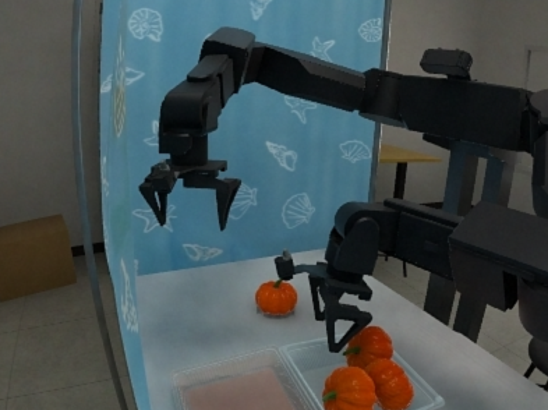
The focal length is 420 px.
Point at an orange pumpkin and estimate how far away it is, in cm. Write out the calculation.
Pixel: (353, 386)
Endpoints: (322, 397), (376, 397)
Span in pixels = 376 - 322 = 54 px
Physical span ~ 7.4 cm
Depth = focal length * physical span / span in pixels = 420 * 7.4 / 54 = 57.6 cm
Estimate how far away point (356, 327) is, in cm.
58.4
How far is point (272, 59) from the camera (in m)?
0.80
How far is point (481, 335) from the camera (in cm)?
221.4
